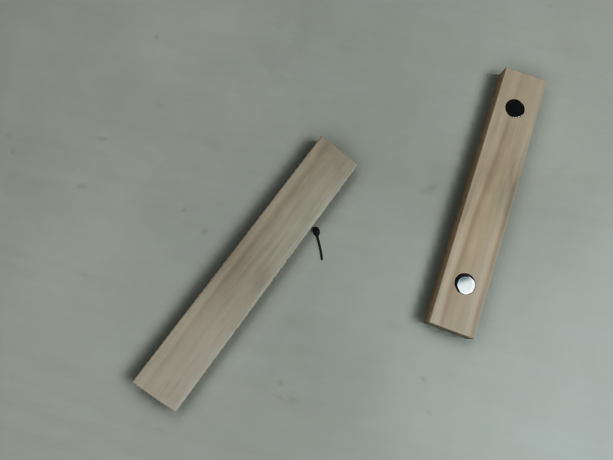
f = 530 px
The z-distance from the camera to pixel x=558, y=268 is 21 cm.
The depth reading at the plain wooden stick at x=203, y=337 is 18 cm.
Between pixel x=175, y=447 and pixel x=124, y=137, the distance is 11 cm.
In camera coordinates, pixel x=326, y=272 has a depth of 20 cm.
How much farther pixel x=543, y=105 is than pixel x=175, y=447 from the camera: 4 cm.
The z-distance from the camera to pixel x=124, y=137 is 20 cm.
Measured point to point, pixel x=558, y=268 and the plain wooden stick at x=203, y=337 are 14 cm apart.
